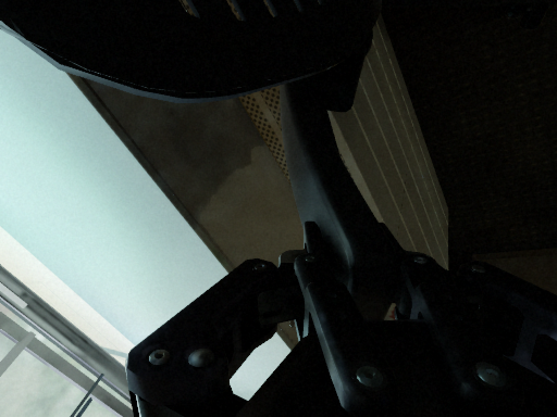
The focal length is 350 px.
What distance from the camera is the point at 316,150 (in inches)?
6.99

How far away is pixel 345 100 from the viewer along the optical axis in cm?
30.6

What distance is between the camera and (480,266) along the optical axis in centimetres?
12.1

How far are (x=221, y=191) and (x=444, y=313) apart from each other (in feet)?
1.058

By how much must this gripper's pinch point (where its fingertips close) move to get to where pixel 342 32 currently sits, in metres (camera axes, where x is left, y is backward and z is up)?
(-0.011, -0.064, 0.136)

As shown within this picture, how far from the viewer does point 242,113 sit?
44.9 cm

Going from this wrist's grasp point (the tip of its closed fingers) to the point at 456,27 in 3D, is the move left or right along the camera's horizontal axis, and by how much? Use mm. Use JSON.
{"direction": "right", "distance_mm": 359}

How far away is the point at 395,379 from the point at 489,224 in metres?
1.174

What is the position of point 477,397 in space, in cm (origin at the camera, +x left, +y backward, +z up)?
(-3.9, -6.8, -3.7)

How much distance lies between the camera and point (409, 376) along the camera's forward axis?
7.9cm

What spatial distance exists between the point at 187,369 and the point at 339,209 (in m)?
0.088

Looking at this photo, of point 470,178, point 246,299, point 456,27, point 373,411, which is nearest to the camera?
point 373,411

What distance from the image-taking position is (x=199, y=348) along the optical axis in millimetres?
85

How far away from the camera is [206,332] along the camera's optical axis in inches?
3.53

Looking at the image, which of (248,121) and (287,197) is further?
(287,197)

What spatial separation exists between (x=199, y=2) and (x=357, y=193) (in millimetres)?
111

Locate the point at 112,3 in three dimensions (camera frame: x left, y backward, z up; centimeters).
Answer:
(6.3, -13.2, 7.8)

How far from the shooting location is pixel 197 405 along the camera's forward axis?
0.257 ft

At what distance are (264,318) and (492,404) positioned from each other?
7.1 cm

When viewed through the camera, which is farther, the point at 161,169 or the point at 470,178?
the point at 470,178

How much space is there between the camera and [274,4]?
192 millimetres

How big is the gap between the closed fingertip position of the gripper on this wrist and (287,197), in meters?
0.329

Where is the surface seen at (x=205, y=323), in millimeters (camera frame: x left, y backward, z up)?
(20, -93, -31)

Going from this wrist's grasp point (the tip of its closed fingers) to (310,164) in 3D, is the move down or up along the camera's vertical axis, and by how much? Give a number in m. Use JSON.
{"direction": "up", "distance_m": 0.037}

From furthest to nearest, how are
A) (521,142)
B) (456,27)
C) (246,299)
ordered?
(521,142) → (456,27) → (246,299)

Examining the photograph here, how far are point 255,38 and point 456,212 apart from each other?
1.068m

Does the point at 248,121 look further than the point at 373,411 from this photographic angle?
Yes
